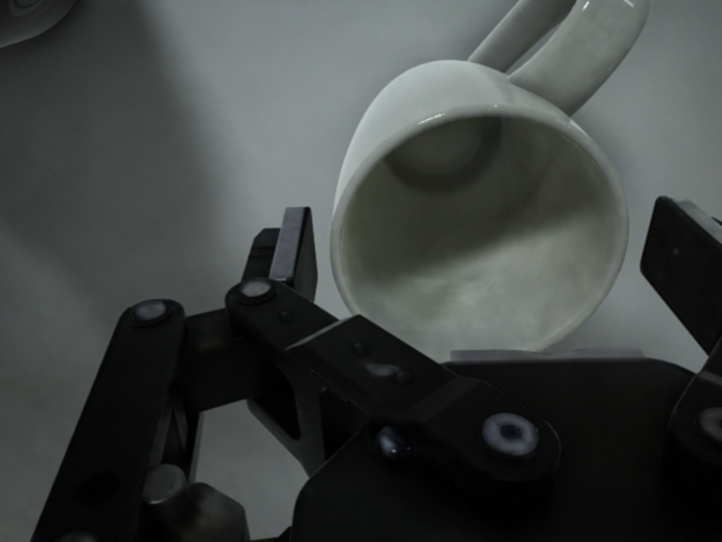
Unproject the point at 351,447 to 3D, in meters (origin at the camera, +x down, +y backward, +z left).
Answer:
(0.023, -0.078, 0.001)

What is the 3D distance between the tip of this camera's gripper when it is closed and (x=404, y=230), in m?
0.046

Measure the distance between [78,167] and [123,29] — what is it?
0.196 feet

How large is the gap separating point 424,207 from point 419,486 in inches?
6.31

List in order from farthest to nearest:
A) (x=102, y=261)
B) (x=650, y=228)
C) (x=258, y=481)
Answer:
(x=258, y=481) → (x=102, y=261) → (x=650, y=228)

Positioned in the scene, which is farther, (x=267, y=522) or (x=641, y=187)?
(x=267, y=522)

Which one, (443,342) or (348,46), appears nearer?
(443,342)

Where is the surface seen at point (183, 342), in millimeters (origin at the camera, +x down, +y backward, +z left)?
(13, -105, 31)

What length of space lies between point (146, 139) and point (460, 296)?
13.9cm

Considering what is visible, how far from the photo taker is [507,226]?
202 millimetres

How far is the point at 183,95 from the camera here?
0.227 metres

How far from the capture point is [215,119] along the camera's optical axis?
232 mm

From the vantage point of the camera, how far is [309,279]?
14.4cm

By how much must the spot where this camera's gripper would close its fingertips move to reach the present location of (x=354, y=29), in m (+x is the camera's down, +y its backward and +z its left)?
(-0.070, -0.048, 0.033)

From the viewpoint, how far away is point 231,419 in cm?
31.1

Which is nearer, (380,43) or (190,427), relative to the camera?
(190,427)

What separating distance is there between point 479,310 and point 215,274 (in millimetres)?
133

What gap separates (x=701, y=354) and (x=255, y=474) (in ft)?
0.776

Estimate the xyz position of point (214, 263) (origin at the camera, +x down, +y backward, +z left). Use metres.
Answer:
(-0.003, -0.264, 0.064)

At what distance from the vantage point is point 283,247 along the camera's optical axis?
0.429 feet

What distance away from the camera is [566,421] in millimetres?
81

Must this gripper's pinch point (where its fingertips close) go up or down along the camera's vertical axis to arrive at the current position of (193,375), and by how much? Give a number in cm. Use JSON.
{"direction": "down", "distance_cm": 3.5}

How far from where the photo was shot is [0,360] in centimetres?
29.3

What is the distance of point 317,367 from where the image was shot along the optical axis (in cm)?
8.9

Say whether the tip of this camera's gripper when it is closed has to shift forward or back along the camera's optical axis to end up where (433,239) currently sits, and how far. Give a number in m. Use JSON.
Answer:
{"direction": "forward", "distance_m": 0.044}

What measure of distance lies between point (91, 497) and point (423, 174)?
0.598 ft

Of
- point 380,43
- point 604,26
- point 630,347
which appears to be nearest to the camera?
point 630,347
